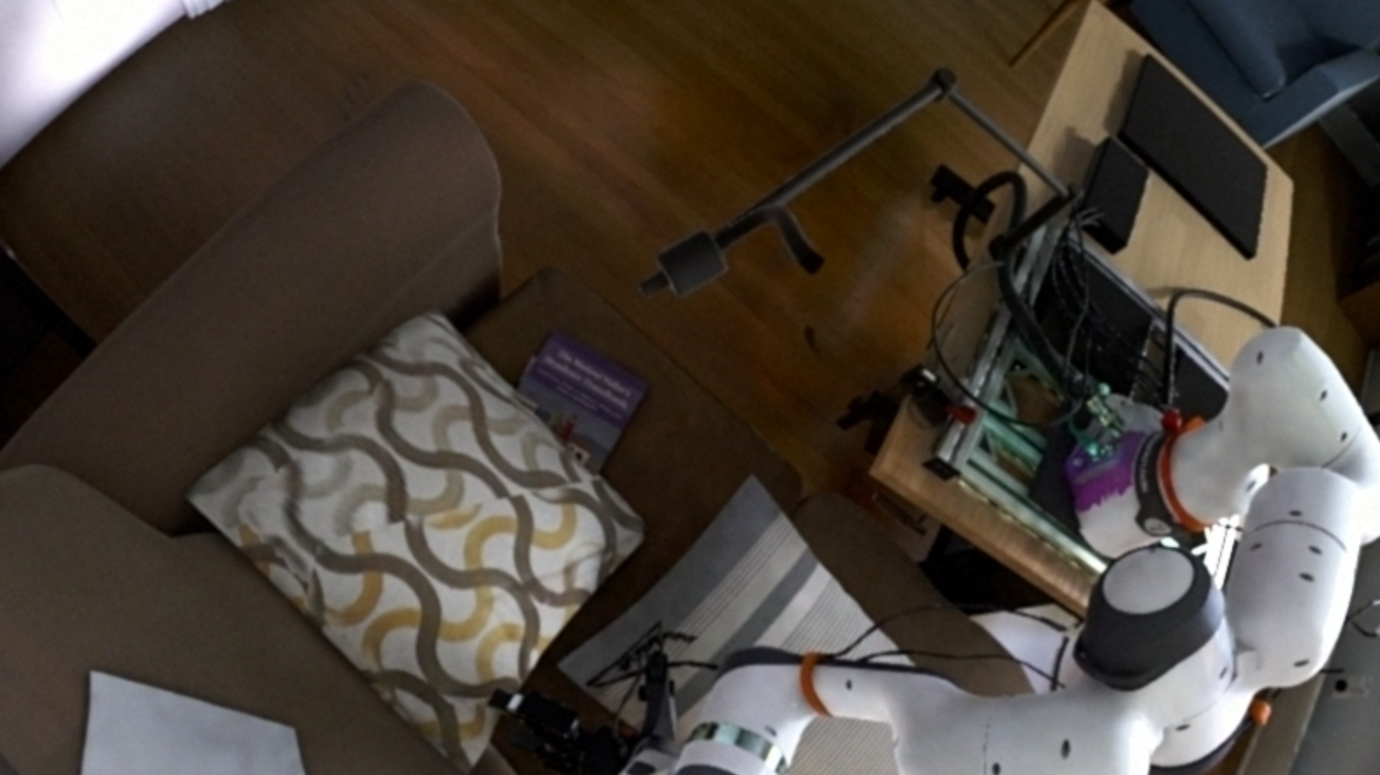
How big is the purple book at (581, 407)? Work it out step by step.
Physical span ≈ 16.3 cm
Endpoints: (523, 373), (622, 431)
Span in the image = √((622 − 523)² + (431 − 373)²) = 115 px
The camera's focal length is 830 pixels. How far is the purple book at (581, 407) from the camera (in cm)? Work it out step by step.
Distance = focal length × physical span / span in the image = 830 × 16.3 / 115 = 117.6 cm
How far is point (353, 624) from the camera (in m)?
0.806
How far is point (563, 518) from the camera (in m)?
1.015
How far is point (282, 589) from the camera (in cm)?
79.3
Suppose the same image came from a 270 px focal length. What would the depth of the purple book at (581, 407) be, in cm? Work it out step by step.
Distance = focal length × physical span / span in the image = 270 × 16.3 / 115 = 38.3 cm
